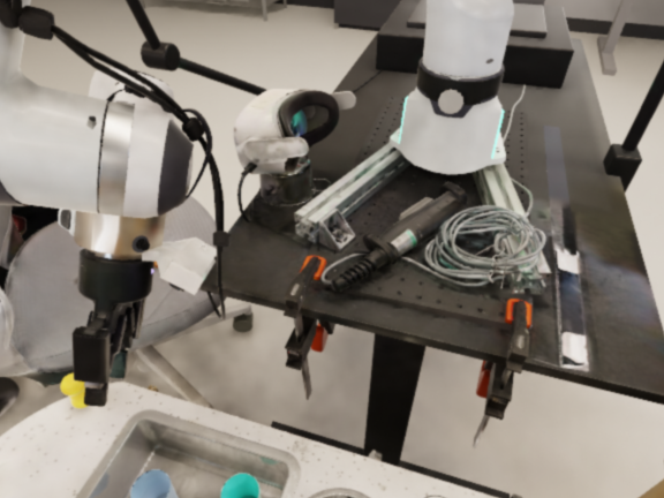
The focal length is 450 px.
Which is nearest the camera out of pixel [518, 389] and pixel [495, 355]? Reply in plain English.
Answer: Pixel [495, 355] sits closer.
I want to know how far the blue cup seen at [160, 491] is from the camera. Roughly is fine. Reply in plain English.
Answer: About 24 inches.
Please tell me the depth of the turquoise cup seen at [243, 487] as seen from the camera. Roughly is fine. Reply in plain English.
Answer: It's 23 inches away.
